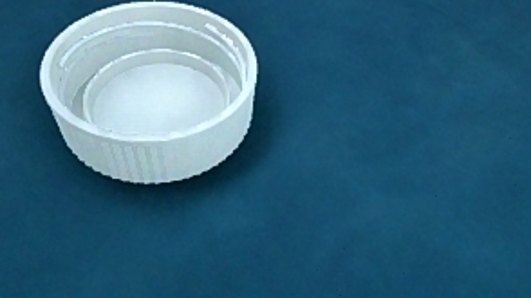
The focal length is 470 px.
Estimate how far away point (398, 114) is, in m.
0.086
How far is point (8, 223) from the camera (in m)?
0.062
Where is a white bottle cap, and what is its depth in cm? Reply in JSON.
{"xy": [141, 118], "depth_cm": 7.4}
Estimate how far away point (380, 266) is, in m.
0.066
